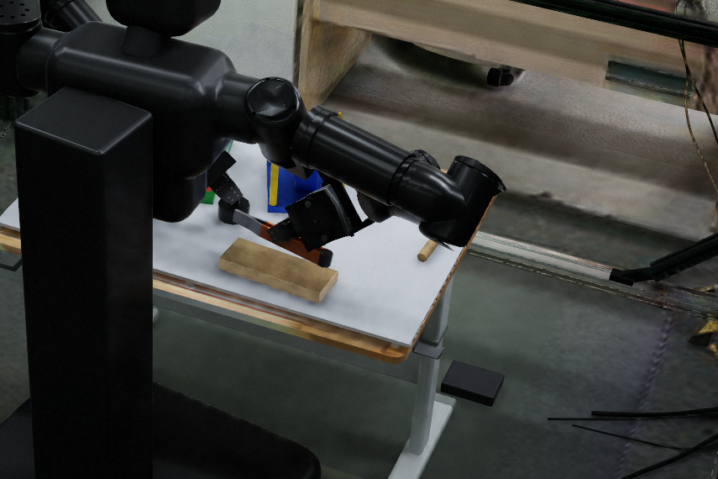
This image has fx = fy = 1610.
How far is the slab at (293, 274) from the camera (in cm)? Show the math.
True size ≈ 20.3 cm
Endpoints: (225, 251), (331, 288)
Apparent size = sqrt((331 - 225)^2 + (288 - 251)^2) = 112 px
Distance from the camera = focal length * true size / apparent size = 1610 * 20.3 / 112 = 291.8 cm
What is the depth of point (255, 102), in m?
2.371
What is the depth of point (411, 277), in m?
2.866
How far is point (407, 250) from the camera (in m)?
2.934
